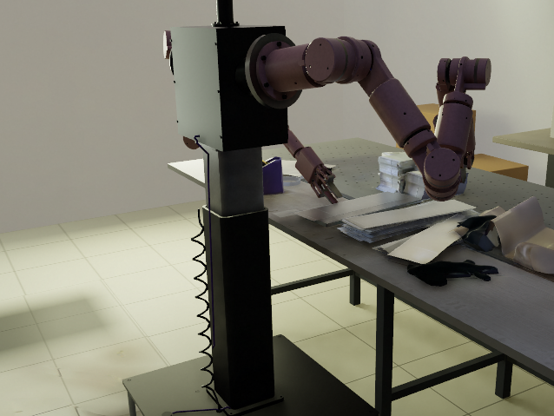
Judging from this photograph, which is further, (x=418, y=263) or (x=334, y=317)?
(x=334, y=317)

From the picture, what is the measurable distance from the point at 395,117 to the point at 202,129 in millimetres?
549

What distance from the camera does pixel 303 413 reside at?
185.5 cm

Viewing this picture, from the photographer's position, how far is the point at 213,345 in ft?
6.27

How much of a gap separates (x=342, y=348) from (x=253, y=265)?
1227 mm

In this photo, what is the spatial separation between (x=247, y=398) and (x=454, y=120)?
99.6cm

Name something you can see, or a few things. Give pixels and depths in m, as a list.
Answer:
- grey sheet (388, 195): 2.082 m
- thin rectangular sheet (425, 250): 1.610 m

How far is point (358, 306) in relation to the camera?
3.27 metres

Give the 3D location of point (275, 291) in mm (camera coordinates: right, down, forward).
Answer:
(-6, 380, 3036)

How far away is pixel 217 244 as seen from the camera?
175.5 centimetres

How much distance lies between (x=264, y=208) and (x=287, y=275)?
76.12 inches

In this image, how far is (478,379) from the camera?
2.59 metres

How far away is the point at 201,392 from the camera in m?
1.98

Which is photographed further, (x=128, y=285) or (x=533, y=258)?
(x=128, y=285)

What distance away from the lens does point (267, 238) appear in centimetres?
178.0

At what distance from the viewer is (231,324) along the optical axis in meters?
1.79

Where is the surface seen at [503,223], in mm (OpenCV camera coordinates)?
(558, 38, 1635)

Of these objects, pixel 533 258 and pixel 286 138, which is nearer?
pixel 533 258
